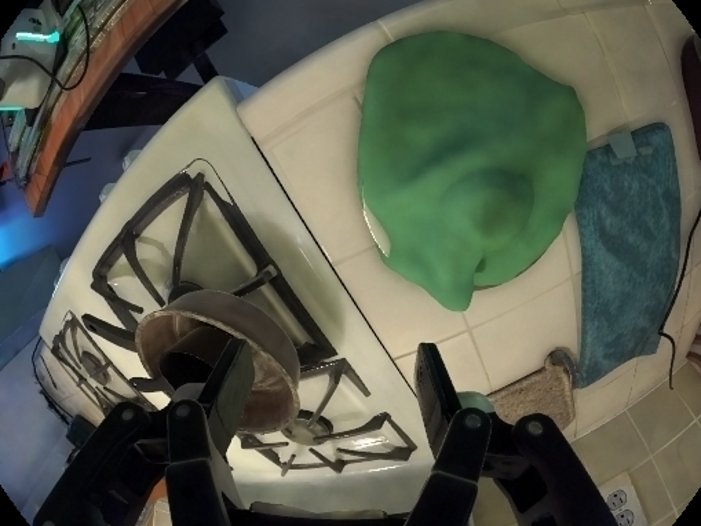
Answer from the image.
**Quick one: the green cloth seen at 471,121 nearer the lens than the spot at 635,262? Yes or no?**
yes

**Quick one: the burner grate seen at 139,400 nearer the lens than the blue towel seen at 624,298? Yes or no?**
no

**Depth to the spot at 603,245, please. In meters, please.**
0.184 meters or so.

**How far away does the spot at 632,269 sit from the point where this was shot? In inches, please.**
The depth is 7.3 inches.

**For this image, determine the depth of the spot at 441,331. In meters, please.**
Looks like 0.246 meters.

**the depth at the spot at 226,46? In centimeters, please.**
Looks like 88.8 centimeters.

